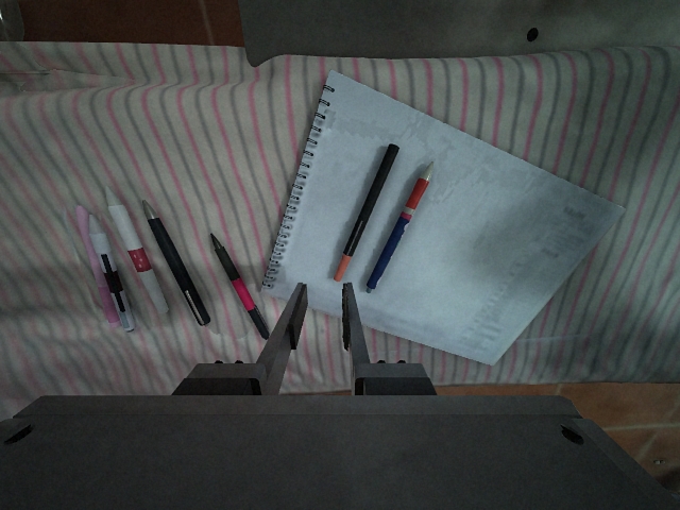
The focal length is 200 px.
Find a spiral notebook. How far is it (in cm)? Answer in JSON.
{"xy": [543, 223], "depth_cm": 19.5}
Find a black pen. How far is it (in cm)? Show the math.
Position in the image: (172, 258)
Edges: (143, 199), (206, 326)
Size in pixels = √((206 - 143)² + (326 - 199)²) = 142 px
Actual size ≈ 14.2 cm
Distance from the camera = focal length × actual size / size in pixels = 200 × 14.2 / 142 = 20.0 cm
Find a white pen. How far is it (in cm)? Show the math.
Position in the image: (121, 299)
Edges: (91, 214), (130, 332)
Size in pixels = √((130 - 91)² + (332 - 214)²) = 124 px
Actual size ≈ 13.6 cm
Distance from the camera = focal length × actual size / size in pixels = 200 × 13.6 / 124 = 21.9 cm
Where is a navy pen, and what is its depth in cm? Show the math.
Position in the image: (409, 214)
Edges: (367, 293), (433, 161)
Size in pixels = √((433 - 367)² + (293 - 161)²) = 148 px
Actual size ≈ 13.6 cm
Distance from the camera = focal length × actual size / size in pixels = 200 × 13.6 / 148 = 18.4 cm
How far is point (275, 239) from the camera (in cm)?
20.8
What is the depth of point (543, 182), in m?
0.18
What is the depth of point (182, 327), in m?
0.24
